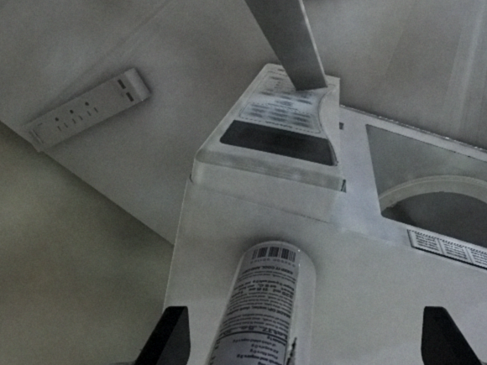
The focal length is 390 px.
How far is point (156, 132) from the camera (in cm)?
59.4
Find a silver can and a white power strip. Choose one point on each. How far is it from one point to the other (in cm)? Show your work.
Silver can: at (250, 360), depth ≈ 19.1 cm
White power strip: at (55, 127), depth ≈ 57.2 cm
Difference across the image ≈ 36.6 cm
Depth difference = 57.2 - 19.1 = 38.1 cm
Total distance = √(difference across the image² + depth difference²) = √(36.6² + 38.1²) = 52.8 cm
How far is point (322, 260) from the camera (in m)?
0.287
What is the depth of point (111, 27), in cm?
52.8
